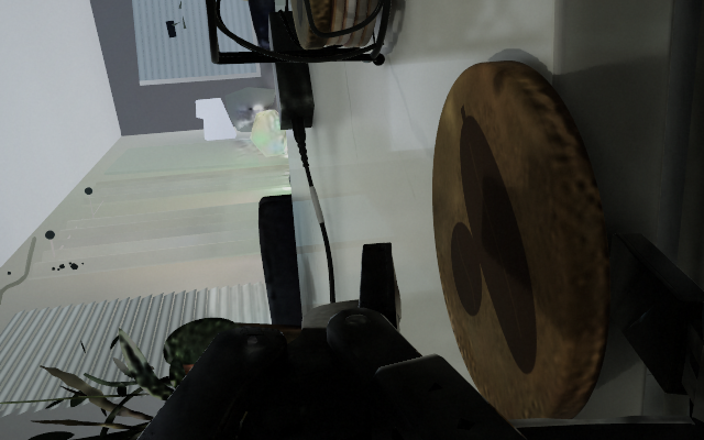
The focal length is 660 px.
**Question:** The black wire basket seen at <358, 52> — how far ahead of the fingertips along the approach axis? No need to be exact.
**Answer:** 6 in.

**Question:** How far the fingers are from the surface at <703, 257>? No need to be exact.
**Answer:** Around 3 in, I'd say.

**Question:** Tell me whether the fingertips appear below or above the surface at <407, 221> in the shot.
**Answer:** The fingertips appear below the surface at <407, 221> in the shot.

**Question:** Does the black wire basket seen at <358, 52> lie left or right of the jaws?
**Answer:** Hmm, left.

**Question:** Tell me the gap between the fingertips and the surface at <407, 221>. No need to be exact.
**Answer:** Something like 6 in.

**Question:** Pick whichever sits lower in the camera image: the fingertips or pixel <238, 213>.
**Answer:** The fingertips are lower in the camera image.

